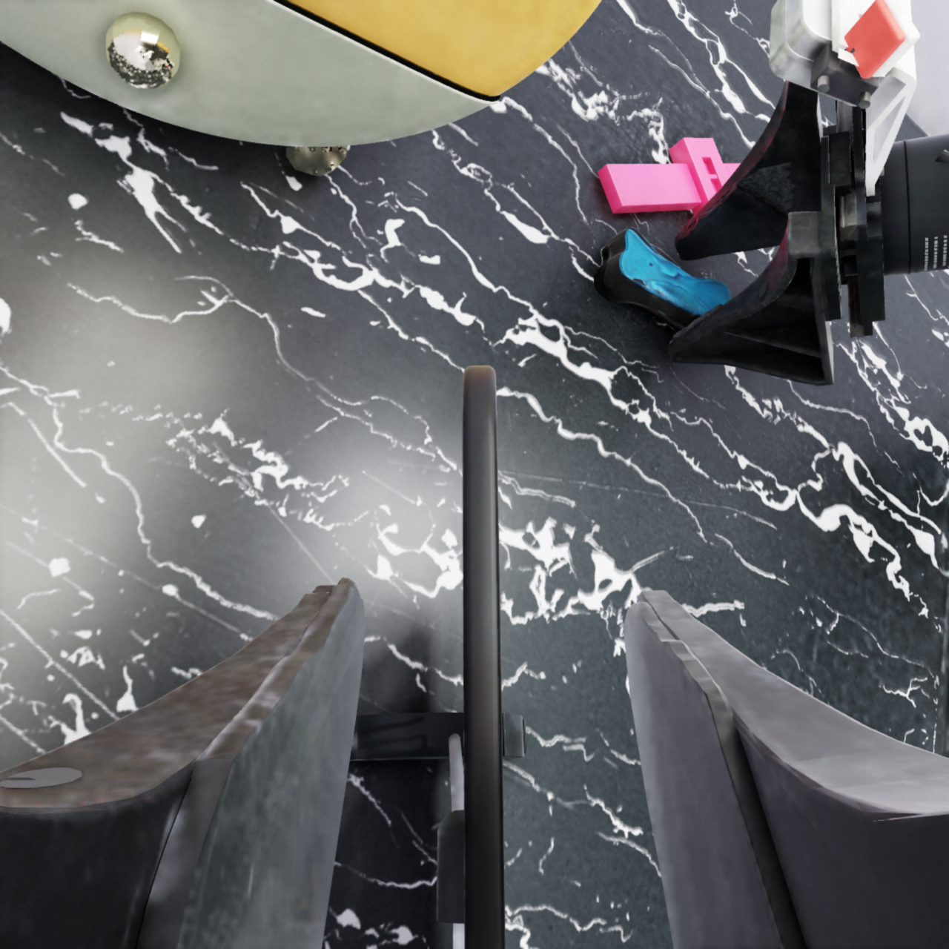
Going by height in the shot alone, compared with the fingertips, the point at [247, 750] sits lower.
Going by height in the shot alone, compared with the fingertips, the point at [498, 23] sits higher.
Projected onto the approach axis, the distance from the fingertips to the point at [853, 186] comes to 0.257 m.
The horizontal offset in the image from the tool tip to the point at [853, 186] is 0.147 m right.
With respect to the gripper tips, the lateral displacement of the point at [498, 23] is 0.002 m right.
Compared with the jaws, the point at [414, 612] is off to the left.
